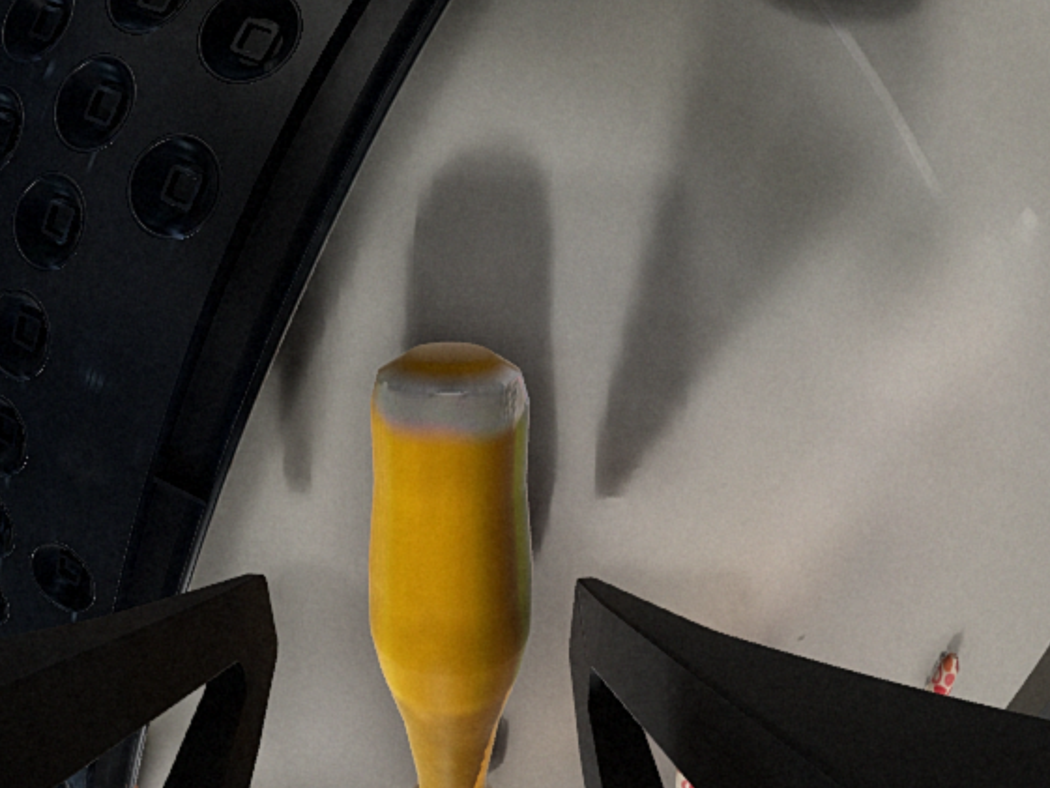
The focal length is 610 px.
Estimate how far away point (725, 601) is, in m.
0.105
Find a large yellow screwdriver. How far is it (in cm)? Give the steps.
Pixel: (450, 674)
Edges: (378, 653), (524, 653)
Apparent size = 524 - 378 = 146 px
Real size ~ 2.1 cm
Depth = focal length * real size / apparent size = 610 * 2.1 / 146 = 8.8 cm
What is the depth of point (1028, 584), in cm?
10.6
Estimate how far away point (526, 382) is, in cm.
9.2
